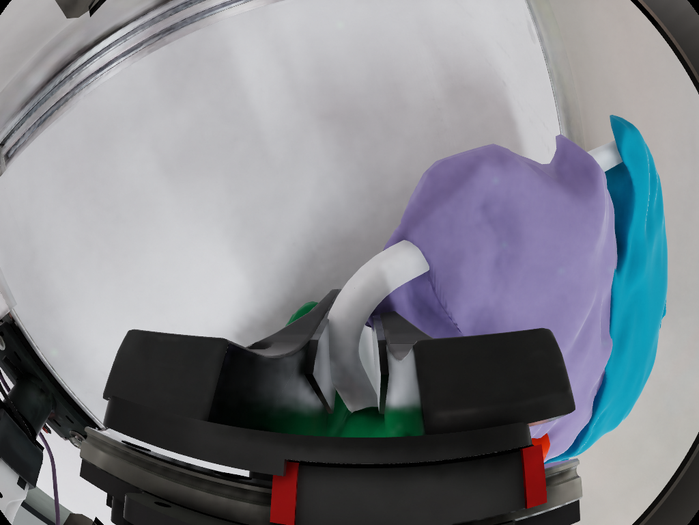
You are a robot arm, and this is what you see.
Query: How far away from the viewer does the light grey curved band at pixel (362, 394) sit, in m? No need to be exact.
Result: 0.11 m.
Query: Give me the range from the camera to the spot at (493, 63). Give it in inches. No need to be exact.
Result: 9 in.
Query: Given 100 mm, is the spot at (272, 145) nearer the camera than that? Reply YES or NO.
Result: NO.
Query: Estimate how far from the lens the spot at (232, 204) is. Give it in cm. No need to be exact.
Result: 22 cm.
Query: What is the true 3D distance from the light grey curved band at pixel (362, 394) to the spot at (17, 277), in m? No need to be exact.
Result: 0.38 m.
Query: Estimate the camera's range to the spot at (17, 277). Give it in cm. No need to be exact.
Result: 17 cm.
